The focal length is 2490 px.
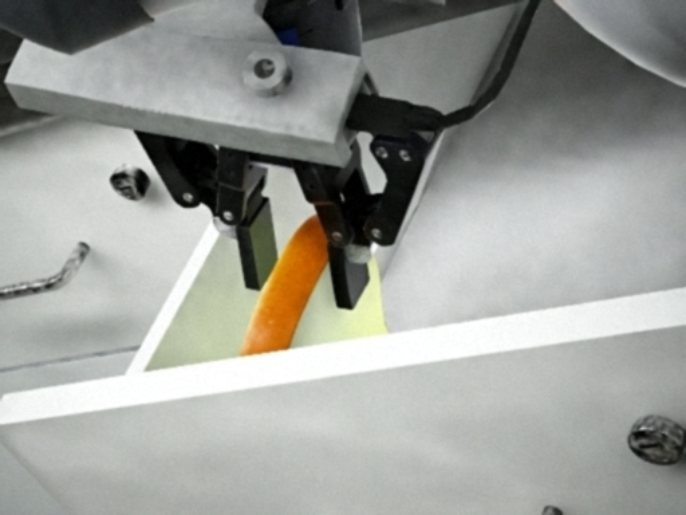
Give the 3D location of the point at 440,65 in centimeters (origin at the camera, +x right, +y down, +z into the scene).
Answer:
(5.1, -10.0, 129.9)

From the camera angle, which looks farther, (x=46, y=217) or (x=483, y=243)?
(x=46, y=217)

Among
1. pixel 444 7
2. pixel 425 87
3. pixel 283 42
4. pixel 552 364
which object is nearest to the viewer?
pixel 552 364

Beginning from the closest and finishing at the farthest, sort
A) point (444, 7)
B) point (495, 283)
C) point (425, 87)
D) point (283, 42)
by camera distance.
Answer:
point (283, 42)
point (444, 7)
point (495, 283)
point (425, 87)

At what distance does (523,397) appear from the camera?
0.910 meters

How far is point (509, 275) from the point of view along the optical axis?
117.6cm

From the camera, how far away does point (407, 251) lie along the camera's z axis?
124.3 centimetres

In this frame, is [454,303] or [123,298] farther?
[123,298]

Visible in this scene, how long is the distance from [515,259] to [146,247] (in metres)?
0.231

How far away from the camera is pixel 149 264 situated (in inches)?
52.37

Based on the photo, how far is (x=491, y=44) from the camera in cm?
133.6

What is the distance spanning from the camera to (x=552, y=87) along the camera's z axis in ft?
4.189

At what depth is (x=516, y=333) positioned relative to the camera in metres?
0.896

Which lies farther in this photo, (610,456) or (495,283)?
(495,283)

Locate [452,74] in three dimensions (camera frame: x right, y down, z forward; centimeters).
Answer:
(5.7, -9.6, 130.6)

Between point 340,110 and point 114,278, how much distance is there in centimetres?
49.0

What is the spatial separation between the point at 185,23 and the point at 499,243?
0.319 meters

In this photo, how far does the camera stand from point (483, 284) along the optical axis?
118.3 cm

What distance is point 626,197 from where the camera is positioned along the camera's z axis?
3.829ft

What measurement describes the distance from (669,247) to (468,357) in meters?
0.241

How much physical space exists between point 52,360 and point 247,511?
425 millimetres

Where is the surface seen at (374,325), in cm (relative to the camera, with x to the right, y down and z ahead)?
(1.4, 3.1, 113.0)

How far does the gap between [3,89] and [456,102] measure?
23.7 cm
